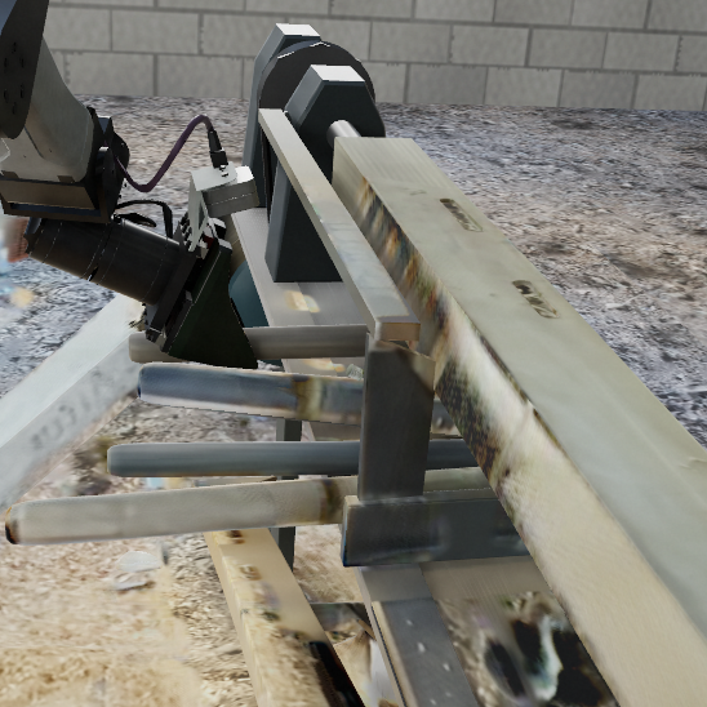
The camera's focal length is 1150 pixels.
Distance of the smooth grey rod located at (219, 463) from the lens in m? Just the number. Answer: 0.84
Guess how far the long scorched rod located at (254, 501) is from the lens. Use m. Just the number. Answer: 0.79
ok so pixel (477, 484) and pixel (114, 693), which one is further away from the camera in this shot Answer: pixel (114, 693)
